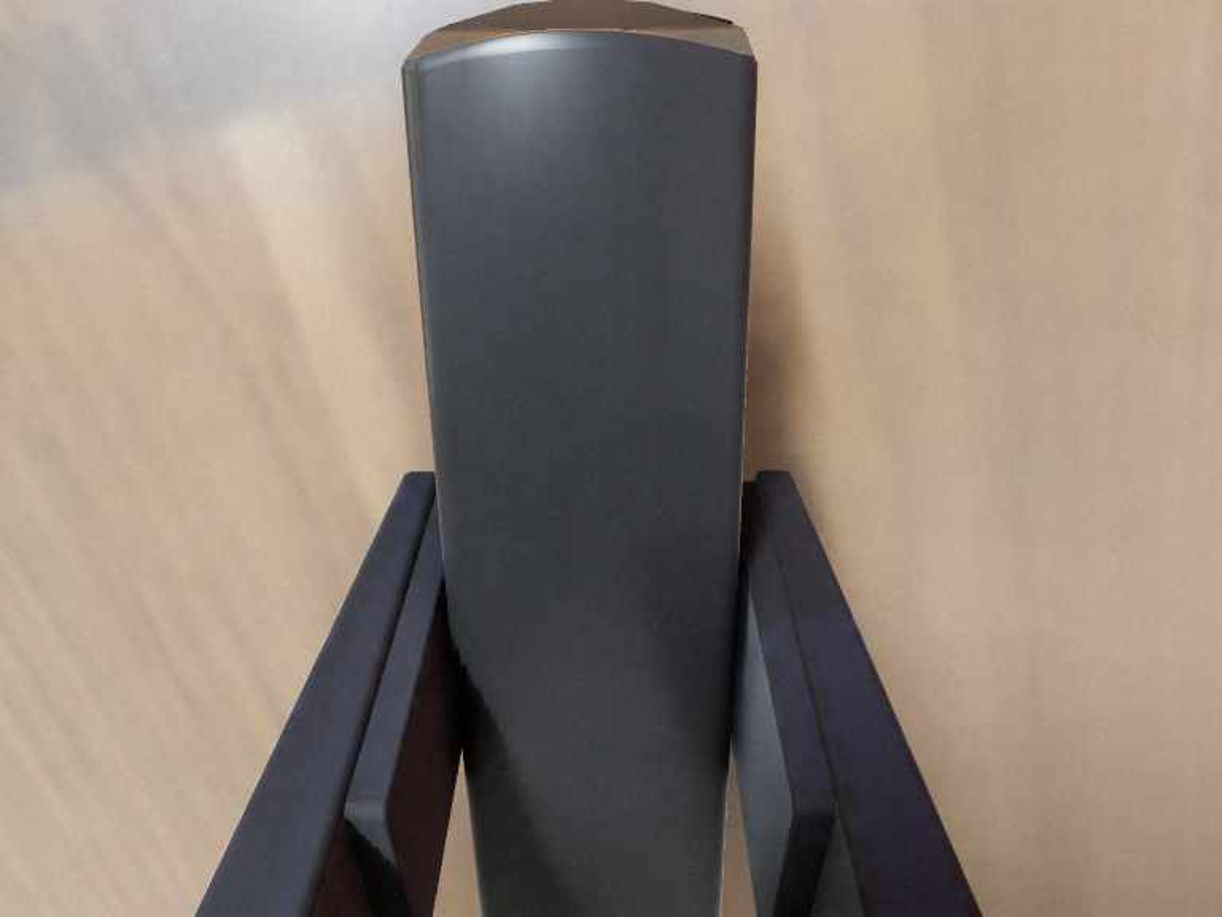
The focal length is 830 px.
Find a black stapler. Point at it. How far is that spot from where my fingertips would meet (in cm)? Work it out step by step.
Where the fingertips would meet: at (598, 553), depth ≈ 9.9 cm
Black stapler: at (522, 226), depth ≈ 6.0 cm
Forward = object depth − fingertip depth = 6.0 − 9.9 = -3.9 cm
Right of the fingertips ≈ -0.5 cm
Down from the fingertips ≈ -2.8 cm
Straight-line distance = √(forward² + right² + down²) = √((-3.9)² + (-0.5)² + (-2.8)²) = 4.8 cm
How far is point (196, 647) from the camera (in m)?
0.139
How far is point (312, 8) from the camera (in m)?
0.106
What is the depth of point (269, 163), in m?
0.113
